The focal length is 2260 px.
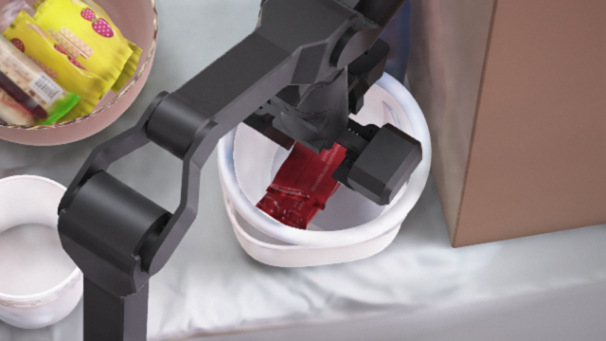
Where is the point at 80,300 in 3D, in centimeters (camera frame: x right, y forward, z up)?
(-19.8, 200.8, -11.6)

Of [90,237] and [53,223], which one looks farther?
[53,223]

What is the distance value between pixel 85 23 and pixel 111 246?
1.716 ft

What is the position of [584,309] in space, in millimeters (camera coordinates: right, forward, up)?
(260, 2086, -128)

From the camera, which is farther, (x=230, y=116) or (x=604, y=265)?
(x=604, y=265)

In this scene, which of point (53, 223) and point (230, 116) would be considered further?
point (53, 223)

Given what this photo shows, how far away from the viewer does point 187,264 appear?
2.029m

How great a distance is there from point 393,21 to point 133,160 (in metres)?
0.281

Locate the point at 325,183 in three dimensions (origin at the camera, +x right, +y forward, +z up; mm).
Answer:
(20, 1984, -11)

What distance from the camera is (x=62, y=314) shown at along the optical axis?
1.985 m

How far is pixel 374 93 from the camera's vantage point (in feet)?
6.717

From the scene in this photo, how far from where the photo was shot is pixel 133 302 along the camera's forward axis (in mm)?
1696

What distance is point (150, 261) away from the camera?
1.608 m

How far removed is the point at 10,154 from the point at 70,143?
2.20 inches

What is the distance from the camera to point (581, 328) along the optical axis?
212.4 cm

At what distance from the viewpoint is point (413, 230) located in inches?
80.72

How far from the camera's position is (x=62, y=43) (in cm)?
209.4

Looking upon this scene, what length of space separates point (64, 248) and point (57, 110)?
41.8 cm

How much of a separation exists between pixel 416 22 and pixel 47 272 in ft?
1.310

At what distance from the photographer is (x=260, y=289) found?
201.9 cm

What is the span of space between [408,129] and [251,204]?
0.526ft
